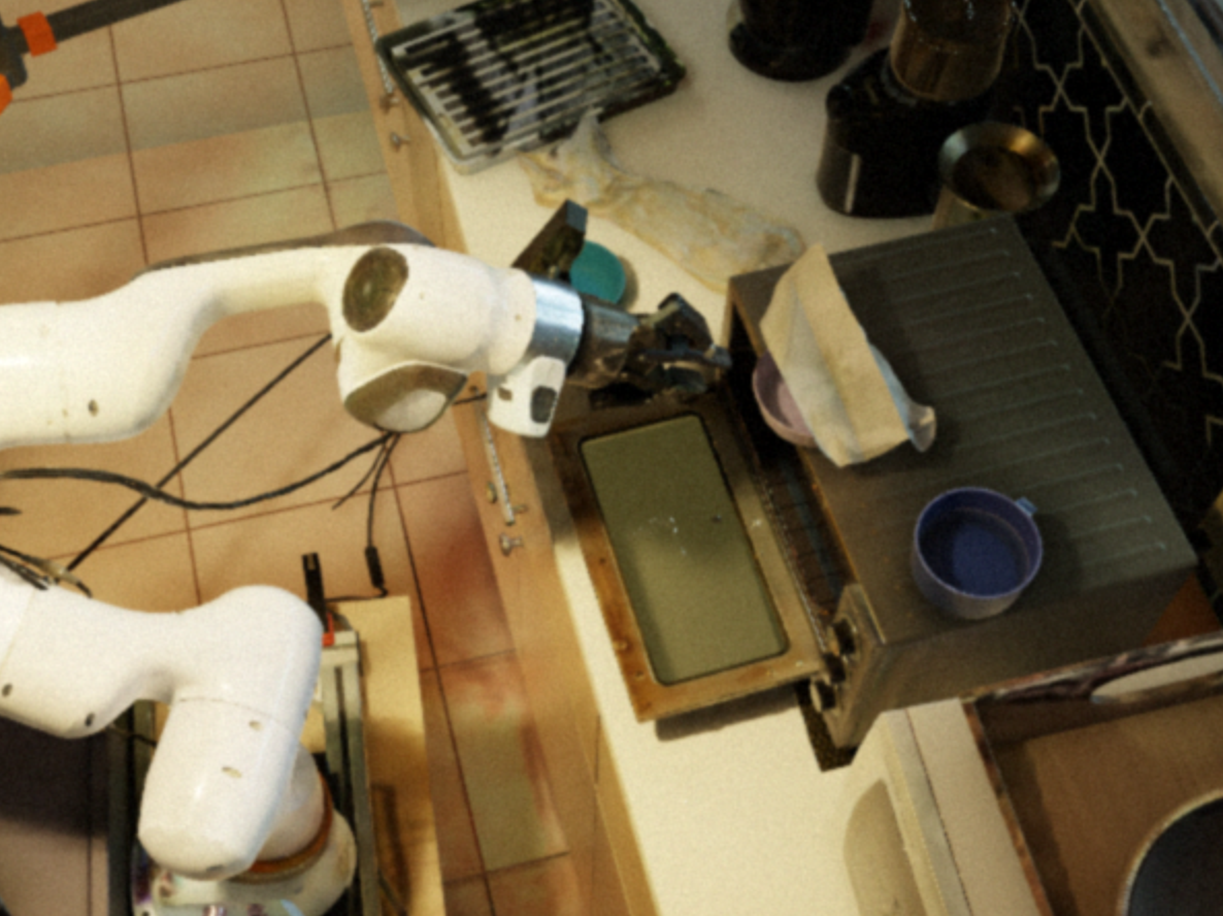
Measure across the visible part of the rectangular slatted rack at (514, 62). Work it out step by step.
Real size: about 29.4 cm
Opposite edges: (423, 107), (630, 24)
Size in pixels = sqrt((630 - 423)^2 + (107 - 24)^2) = 223 px
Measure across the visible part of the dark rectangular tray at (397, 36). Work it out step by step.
Real size: about 32.3 cm
Opposite edges: (414, 110), (647, 17)
Size in pixels = sqrt((647 - 414)^2 + (110 - 17)^2) = 251 px
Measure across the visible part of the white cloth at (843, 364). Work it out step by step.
Real size: about 8.3 cm
Opposite edges: (794, 398), (872, 346)
Size in pixels = sqrt((872 - 794)^2 + (398 - 346)^2) = 94 px
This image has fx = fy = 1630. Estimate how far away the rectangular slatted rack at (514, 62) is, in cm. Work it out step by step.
Distance = focal length * real size / size in pixels = 1630 * 29.4 / 223 = 214.9 cm
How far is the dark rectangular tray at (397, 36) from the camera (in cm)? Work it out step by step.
Distance = focal length * real size / size in pixels = 1630 * 32.3 / 251 = 209.8 cm
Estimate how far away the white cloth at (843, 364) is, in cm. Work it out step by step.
Distance = focal length * real size / size in pixels = 1630 * 8.3 / 94 = 143.9 cm
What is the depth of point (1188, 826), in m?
1.203
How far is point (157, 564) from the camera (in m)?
2.751
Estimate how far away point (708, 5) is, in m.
2.131
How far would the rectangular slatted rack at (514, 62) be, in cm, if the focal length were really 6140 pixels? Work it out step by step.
Distance = focal length * real size / size in pixels = 6140 * 29.4 / 223 = 809.5 cm
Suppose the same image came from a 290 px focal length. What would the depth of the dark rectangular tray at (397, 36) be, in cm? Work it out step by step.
Distance = focal length * real size / size in pixels = 290 * 32.3 / 251 = 37.3 cm
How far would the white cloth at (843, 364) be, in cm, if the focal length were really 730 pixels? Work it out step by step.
Distance = focal length * real size / size in pixels = 730 * 8.3 / 94 = 64.5 cm
